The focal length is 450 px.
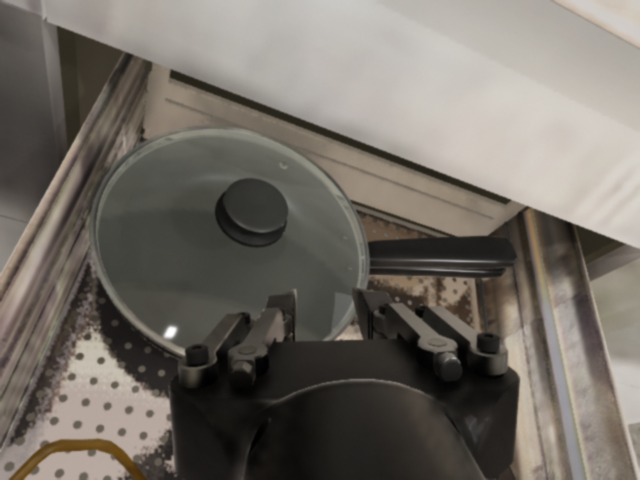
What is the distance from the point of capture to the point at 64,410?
31.5cm

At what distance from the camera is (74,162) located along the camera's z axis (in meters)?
0.260

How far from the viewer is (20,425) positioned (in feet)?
0.990

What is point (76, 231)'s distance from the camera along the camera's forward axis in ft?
1.014

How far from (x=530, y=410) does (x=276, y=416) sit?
38.4 centimetres

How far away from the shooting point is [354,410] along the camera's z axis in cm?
8.2

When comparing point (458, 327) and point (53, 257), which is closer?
point (458, 327)

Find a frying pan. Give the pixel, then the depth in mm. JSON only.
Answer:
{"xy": [473, 272], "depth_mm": 439}

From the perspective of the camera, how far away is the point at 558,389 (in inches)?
15.33

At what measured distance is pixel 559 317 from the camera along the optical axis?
15.81 inches

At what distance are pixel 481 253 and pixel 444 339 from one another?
0.327m

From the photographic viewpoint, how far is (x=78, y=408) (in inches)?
12.56

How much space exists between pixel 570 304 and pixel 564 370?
57 mm

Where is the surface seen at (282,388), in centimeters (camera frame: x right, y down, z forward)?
(-0.9, 3.8, 11.5)

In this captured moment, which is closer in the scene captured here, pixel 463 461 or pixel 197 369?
pixel 463 461

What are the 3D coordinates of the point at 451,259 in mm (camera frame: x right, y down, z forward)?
(122, 18, 422)

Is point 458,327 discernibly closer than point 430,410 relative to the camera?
No

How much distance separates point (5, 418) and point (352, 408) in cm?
28.8
